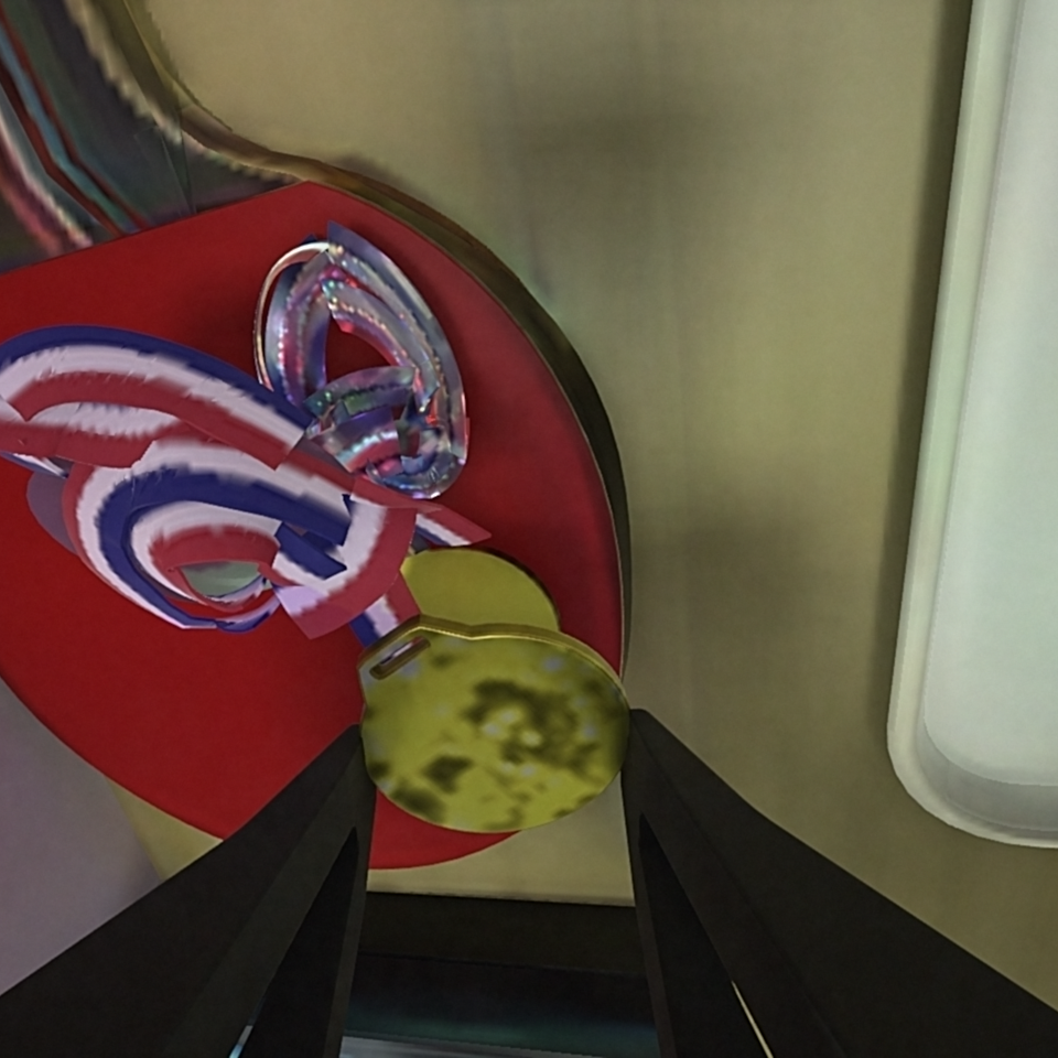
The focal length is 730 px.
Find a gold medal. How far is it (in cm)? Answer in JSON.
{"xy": [147, 442], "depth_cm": 7.6}
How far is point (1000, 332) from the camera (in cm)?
11.8
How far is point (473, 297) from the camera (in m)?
0.122
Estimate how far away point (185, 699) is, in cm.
18.0
